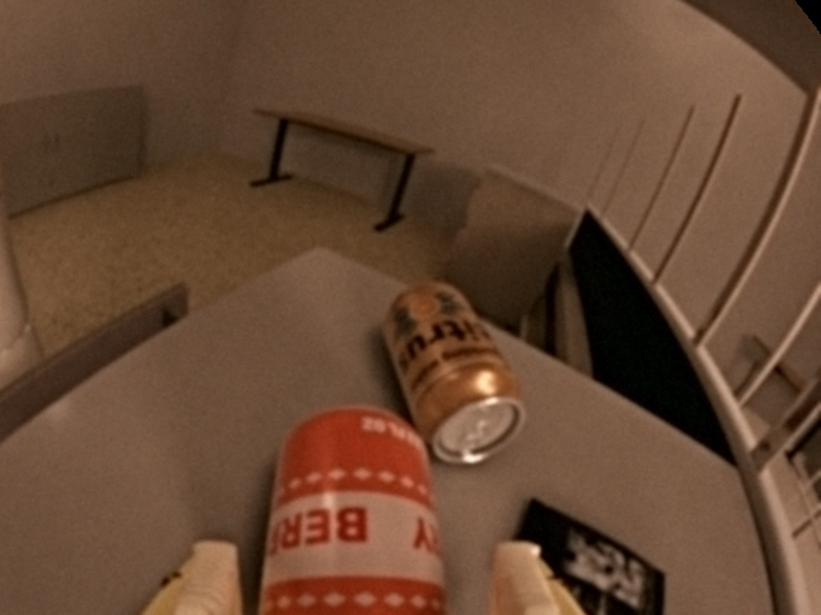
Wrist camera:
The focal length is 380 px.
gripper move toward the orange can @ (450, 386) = Right 43 millimetres, then up 71 millimetres, then forward 49 millimetres.
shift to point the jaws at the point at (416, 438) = Right 20 millimetres, then up 49 millimetres.
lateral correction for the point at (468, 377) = Right 52 millimetres.
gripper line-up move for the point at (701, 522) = Right 294 millimetres, then down 56 millimetres.
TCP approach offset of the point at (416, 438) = 10 millimetres.
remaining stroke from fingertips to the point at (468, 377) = 47 millimetres.
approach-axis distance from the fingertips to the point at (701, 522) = 93 millimetres.
